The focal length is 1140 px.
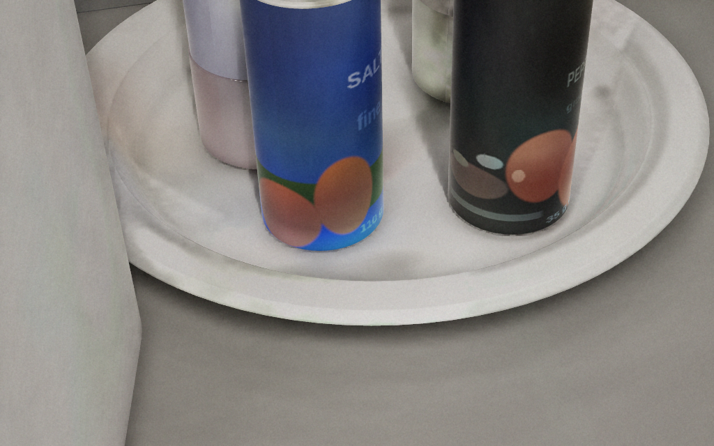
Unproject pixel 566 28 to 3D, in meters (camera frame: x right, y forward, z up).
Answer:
(0.059, 0.324, 0.055)

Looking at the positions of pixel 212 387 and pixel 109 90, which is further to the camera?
pixel 109 90

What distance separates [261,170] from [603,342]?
0.117 meters

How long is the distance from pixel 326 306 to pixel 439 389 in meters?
0.040

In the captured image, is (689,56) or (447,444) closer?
(447,444)

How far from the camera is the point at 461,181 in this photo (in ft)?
1.206

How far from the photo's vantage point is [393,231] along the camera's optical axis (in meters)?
0.375

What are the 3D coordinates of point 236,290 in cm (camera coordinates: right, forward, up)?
(-3.5, 33.0, -1.9)

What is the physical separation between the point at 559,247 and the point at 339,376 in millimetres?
77

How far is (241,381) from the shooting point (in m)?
0.328

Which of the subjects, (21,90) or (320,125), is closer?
(21,90)

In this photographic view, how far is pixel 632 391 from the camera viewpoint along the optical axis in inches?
12.66

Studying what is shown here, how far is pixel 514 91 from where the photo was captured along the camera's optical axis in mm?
334

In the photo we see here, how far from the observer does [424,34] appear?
419mm

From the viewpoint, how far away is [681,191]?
36.0cm

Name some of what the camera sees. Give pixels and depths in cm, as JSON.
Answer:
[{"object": "small blue salt can", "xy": [334, 97], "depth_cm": 32.9}, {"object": "small dark pepper can", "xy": [497, 185], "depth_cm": 35.8}]

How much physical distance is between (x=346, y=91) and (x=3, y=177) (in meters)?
0.132

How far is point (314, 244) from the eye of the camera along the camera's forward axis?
36.5 cm
